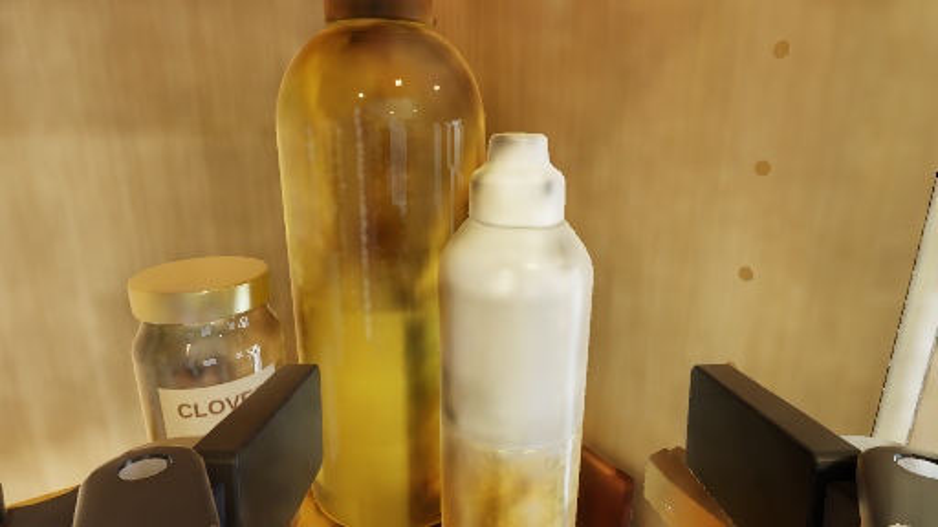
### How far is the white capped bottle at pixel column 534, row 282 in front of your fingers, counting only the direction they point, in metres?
0.057 m

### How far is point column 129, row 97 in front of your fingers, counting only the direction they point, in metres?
0.167 m

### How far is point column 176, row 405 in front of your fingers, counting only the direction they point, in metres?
0.093 m

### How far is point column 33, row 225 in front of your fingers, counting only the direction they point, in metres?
0.150 m

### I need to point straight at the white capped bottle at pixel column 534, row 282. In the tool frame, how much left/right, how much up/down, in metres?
0.013 m right, 0.015 m up

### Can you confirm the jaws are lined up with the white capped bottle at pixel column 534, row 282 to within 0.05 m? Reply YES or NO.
YES

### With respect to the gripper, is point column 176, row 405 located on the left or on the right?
left

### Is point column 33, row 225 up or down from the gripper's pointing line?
up

